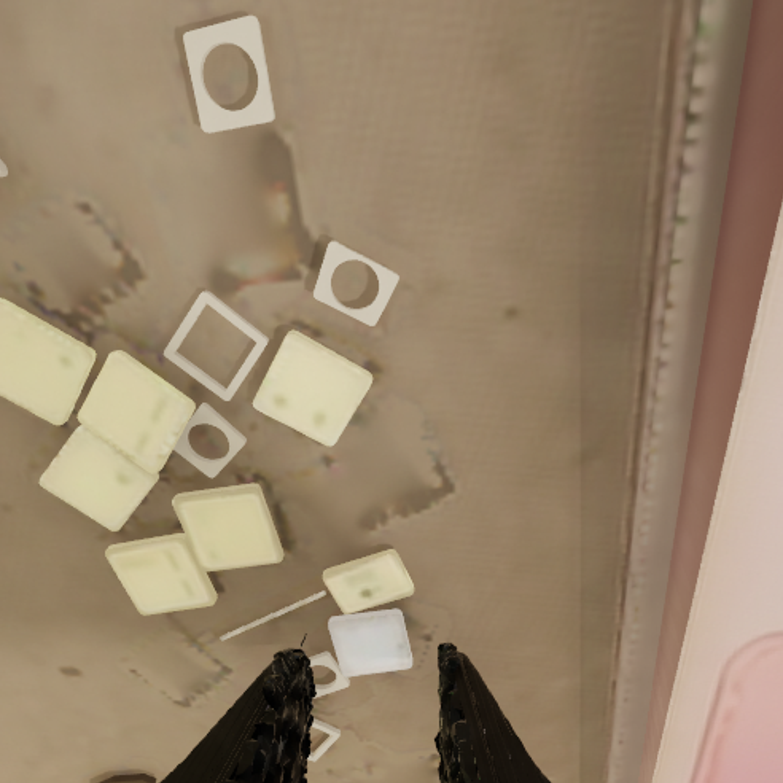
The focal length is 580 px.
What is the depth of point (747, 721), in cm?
10.2
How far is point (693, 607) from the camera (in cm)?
8.8
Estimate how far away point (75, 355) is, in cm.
8.4
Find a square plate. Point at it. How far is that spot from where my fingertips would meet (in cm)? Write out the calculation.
Where the fingertips would meet: at (373, 677), depth ≈ 10.3 cm
Square plate: at (342, 255), depth ≈ 7.8 cm
Forward = object depth − fingertip depth = 7.8 − 10.3 = -2.5 cm
Right of the fingertips ≈ -0.3 cm
Down from the fingertips ≈ -6.5 cm
Distance = √(forward² + right² + down²) = √((-2.5)² + (-0.3)² + (-6.5)²) = 7.0 cm
